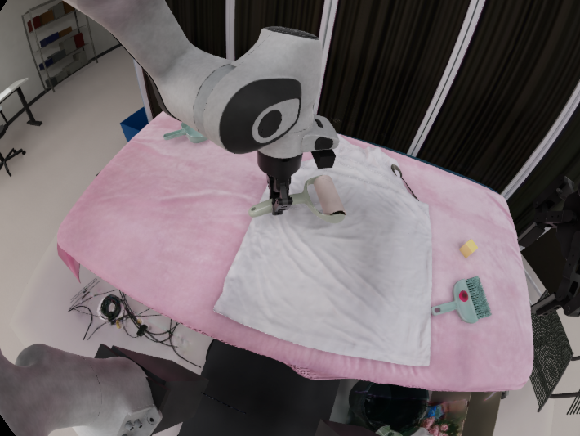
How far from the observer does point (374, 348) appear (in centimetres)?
40.8

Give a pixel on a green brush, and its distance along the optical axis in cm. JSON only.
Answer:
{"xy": [474, 302], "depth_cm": 46.6}

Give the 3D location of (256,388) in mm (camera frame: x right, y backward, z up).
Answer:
(-135, -794, -655)

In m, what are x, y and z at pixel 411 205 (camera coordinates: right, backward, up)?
(0.334, -0.628, 0.033)

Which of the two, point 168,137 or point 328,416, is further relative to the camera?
point 328,416

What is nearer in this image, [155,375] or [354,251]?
[155,375]

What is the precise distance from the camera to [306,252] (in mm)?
530

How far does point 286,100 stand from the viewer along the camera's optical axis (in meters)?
0.23

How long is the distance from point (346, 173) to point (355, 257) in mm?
262

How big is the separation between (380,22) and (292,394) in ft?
4.68

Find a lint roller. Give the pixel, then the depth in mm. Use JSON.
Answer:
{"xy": [336, 209], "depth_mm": 496}

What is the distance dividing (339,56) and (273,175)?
0.76 metres

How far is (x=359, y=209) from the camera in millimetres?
607

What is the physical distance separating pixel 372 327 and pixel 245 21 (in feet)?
4.18

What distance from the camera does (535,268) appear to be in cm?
94.5

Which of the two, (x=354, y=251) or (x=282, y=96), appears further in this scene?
(x=354, y=251)

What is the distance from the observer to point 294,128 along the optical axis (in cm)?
31.5

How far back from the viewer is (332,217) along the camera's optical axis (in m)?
0.50

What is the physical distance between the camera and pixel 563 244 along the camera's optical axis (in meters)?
0.14
